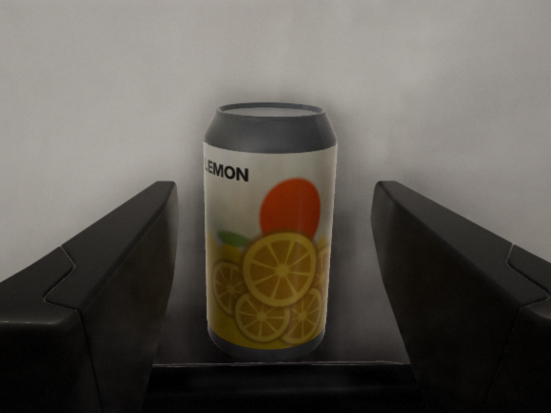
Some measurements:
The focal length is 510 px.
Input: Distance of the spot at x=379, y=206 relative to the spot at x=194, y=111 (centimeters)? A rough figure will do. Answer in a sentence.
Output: distance from the spot at x=194, y=111 to the spot at x=379, y=206 is roughly 5cm
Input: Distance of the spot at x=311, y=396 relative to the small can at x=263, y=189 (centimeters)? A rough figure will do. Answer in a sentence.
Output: distance from the small can at x=263, y=189 to the spot at x=311, y=396 is roughly 5cm
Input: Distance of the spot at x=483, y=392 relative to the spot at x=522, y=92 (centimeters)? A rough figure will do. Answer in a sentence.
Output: distance from the spot at x=522, y=92 to the spot at x=483, y=392 is roughly 8cm
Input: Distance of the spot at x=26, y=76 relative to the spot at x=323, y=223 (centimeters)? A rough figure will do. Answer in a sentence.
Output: distance from the spot at x=323, y=223 to the spot at x=26, y=76 is roughly 8cm
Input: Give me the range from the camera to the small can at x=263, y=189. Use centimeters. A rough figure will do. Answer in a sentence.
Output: The z-distance from the camera to the small can at x=263, y=189 is 10cm.
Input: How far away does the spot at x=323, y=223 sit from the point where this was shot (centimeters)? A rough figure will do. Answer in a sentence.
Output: The spot at x=323, y=223 is at a depth of 11cm.
